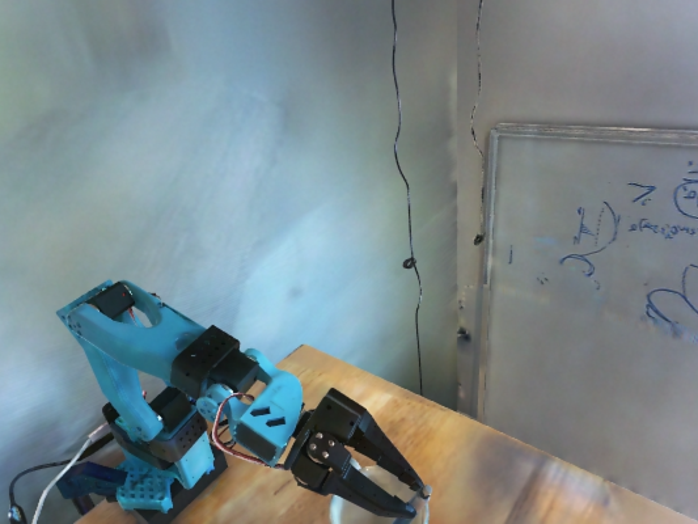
<question>Tell me which of the point at (178, 55) and the point at (603, 74) sits nearer to the lens. Answer in a sentence.</question>
<answer>Of the point at (603, 74) and the point at (178, 55), the one nearer the lens is the point at (178, 55).</answer>
<question>how far away is the point at (89, 345) from the camera in this shot
Answer in a sentence.</question>
<answer>Judging by eye, the point at (89, 345) is 40.5 cm from the camera.</answer>
<question>As seen in the photo, which lies farther from the camera: the point at (686, 249) or the point at (489, 149)? Answer in a sentence.</question>
<answer>Of the point at (686, 249) and the point at (489, 149), the one sitting further away is the point at (489, 149).</answer>
<question>which is nearer, the point at (207, 8) or the point at (364, 342)
Answer in a sentence.</question>
<answer>Between the point at (364, 342) and the point at (207, 8), the nearer to the camera turns out to be the point at (207, 8).</answer>
